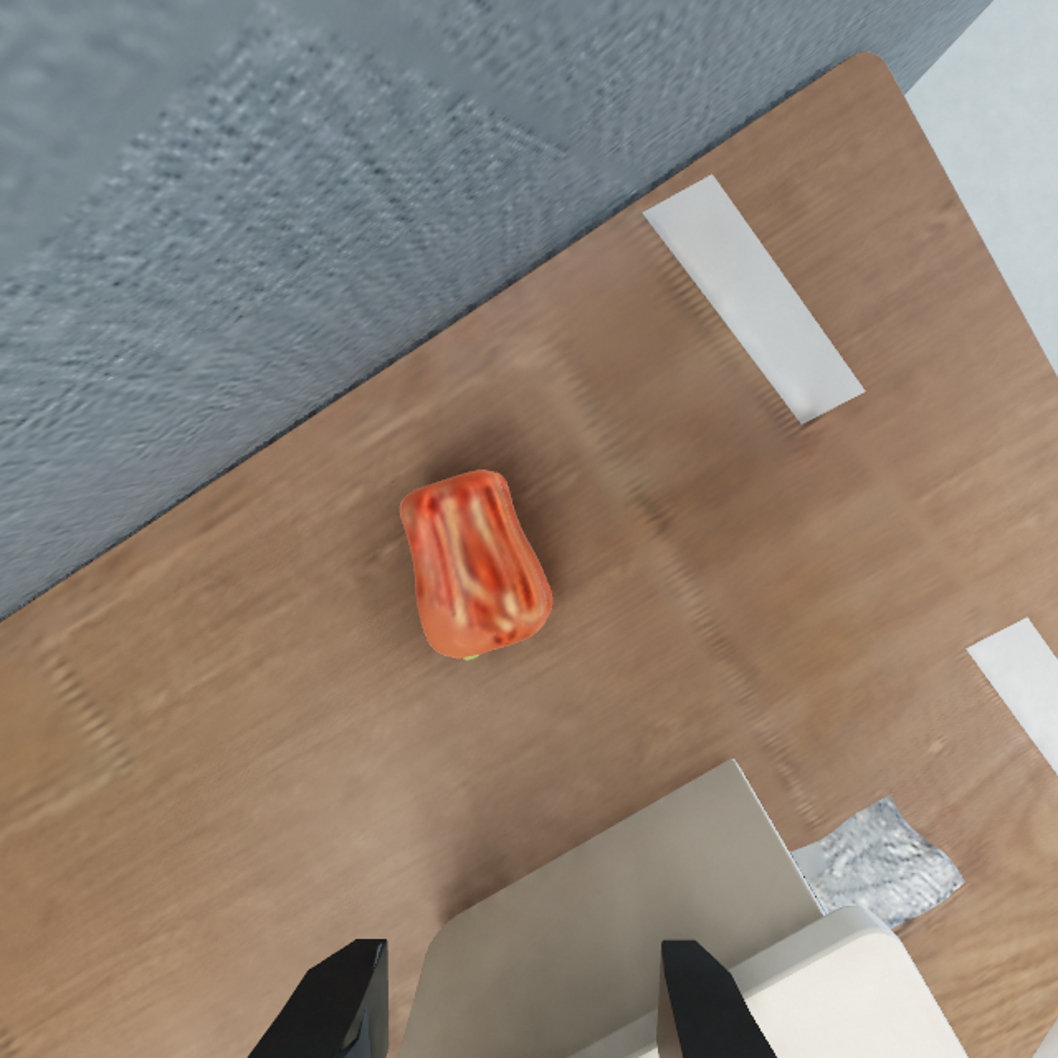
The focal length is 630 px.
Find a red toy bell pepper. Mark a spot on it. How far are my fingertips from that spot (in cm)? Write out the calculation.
Where the fingertips would meet: at (522, 983), depth ≈ 12.2 cm
Red toy bell pepper: at (496, 572), depth ≈ 19.1 cm
Forward = object depth - fingertip depth = 19.1 - 12.2 = 6.9 cm
Right of the fingertips ≈ -1.2 cm
Down from the fingertips ≈ -7.5 cm
Total distance = √(forward² + right² + down²) = √(6.9² + (-1.2)² + (-7.5)²) = 10.3 cm
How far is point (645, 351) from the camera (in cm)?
22.1
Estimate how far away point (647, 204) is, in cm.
21.6
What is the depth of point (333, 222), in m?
0.12
